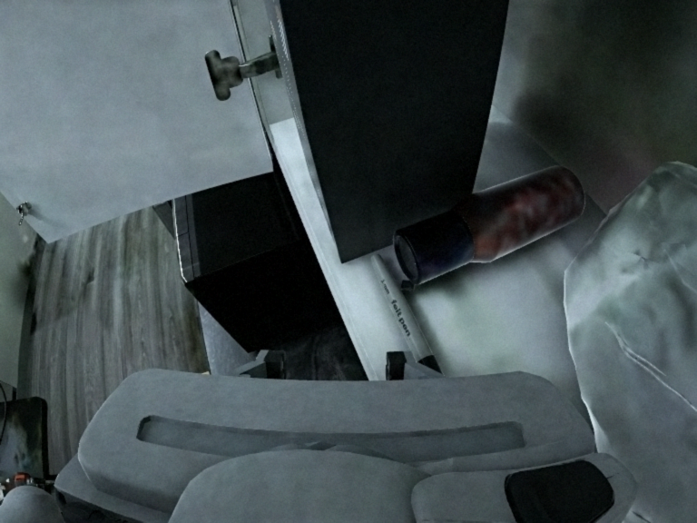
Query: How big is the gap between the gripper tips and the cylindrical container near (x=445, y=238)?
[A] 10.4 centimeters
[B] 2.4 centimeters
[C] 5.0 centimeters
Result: A
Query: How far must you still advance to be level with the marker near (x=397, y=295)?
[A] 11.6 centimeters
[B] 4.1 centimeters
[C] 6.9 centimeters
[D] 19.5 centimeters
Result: B
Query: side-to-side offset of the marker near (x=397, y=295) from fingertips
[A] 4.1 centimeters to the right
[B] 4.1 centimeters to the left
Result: A
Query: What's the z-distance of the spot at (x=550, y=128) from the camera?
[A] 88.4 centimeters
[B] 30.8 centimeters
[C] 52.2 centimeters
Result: B
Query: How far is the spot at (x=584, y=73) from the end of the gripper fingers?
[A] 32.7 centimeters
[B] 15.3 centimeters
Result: A
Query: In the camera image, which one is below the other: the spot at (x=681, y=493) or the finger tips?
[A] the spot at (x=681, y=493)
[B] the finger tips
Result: A
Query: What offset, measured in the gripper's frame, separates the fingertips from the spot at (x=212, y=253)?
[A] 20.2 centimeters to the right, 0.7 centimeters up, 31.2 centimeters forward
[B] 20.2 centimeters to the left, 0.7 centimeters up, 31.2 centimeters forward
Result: B
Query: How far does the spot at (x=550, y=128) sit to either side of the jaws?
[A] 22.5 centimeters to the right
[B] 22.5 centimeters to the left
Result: A
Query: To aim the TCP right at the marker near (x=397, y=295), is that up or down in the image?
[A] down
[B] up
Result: B
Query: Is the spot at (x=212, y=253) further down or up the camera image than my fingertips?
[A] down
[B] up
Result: B
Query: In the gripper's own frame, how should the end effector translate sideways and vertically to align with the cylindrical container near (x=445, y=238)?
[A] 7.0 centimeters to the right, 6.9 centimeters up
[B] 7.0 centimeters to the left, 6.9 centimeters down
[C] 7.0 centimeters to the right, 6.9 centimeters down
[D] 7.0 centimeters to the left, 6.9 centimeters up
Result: A
